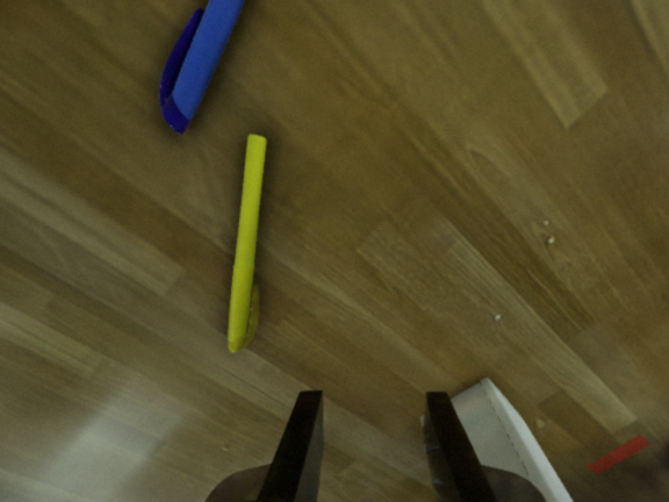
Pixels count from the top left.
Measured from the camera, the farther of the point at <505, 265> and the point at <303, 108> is the point at <505, 265>.
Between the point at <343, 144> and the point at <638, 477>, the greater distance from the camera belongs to the point at <638, 477>.
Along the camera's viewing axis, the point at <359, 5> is 5 inches out.
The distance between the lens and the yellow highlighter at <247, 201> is 6 inches.
